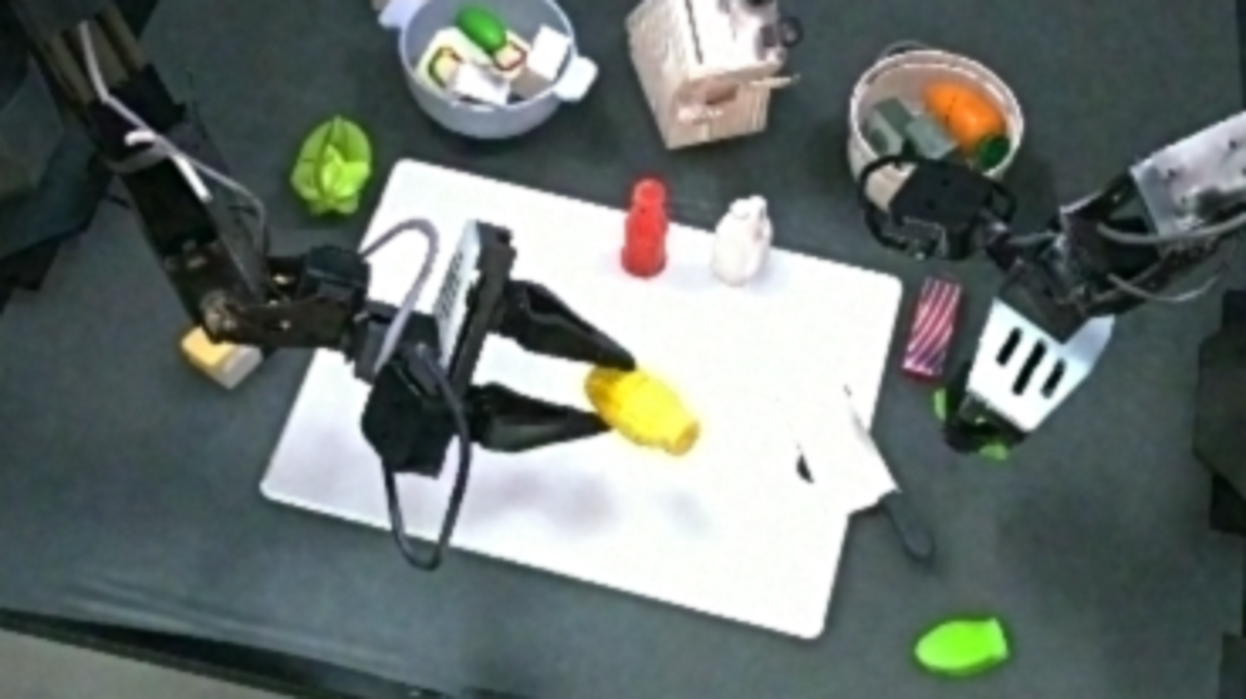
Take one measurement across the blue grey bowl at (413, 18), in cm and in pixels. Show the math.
Physical span: about 12.3 cm
Edges: (412, 91), (559, 7)
Apparent span = sqrt((559 - 412)^2 + (91 - 7)^2) = 169 px
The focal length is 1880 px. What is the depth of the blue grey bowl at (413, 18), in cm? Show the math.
Depth = focal length * physical span / apparent span = 1880 * 12.3 / 169 = 136.8 cm
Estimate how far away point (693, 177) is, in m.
1.308
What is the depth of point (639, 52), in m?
1.321
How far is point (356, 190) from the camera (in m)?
1.241
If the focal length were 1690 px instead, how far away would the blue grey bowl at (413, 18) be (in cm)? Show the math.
Depth = focal length * physical span / apparent span = 1690 * 12.3 / 169 = 123.0 cm
